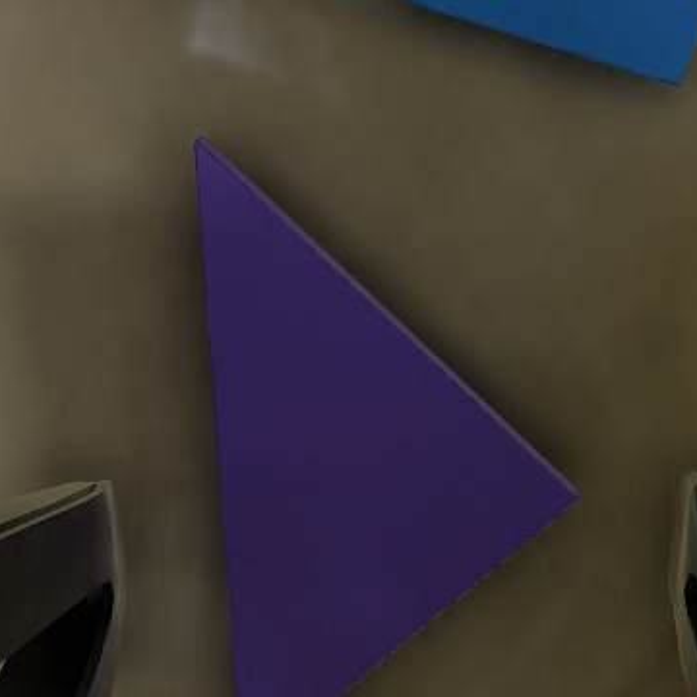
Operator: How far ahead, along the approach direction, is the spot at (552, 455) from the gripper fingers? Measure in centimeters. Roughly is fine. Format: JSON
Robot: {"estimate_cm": 1}
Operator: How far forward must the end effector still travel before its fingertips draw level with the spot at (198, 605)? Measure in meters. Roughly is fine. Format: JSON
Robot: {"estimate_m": 0.01}
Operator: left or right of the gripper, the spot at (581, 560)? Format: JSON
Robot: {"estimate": "right"}
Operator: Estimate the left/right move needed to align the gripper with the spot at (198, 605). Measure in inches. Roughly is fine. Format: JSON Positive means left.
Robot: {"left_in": 1}
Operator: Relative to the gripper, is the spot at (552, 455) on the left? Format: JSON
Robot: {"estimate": false}
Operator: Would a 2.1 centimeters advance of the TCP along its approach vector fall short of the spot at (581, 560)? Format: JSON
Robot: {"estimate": false}
